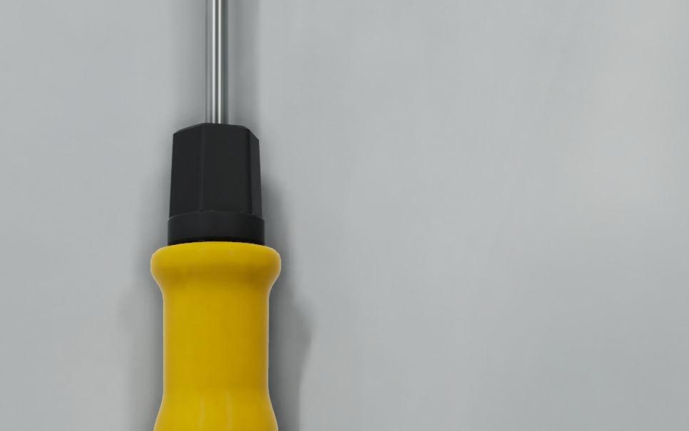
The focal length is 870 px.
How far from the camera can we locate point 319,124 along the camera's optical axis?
5.78 inches

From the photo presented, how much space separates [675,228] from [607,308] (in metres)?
0.02

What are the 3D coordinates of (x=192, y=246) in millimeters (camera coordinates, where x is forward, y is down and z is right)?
(122, 4, -21)

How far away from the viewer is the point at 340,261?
142 millimetres

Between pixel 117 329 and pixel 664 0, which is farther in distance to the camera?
pixel 664 0

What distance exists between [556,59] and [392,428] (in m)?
0.07

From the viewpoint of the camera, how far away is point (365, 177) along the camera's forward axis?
14.6 centimetres

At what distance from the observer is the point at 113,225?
0.458ft

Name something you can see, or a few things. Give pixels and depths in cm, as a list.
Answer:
- screwdriver shaft [230,199]: 12.7 cm
- yellow screwdriver handle [224,335]: 12.1 cm

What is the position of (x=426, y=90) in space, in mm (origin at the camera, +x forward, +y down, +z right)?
(150, -22, 14)

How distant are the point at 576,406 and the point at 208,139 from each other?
0.240 feet

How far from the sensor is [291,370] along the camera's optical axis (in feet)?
0.45

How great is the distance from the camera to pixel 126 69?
0.476 ft

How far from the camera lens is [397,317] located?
0.464 ft

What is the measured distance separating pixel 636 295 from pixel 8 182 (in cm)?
10.5

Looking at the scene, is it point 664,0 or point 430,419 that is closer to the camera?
point 430,419

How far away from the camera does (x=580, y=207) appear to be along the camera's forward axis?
149mm
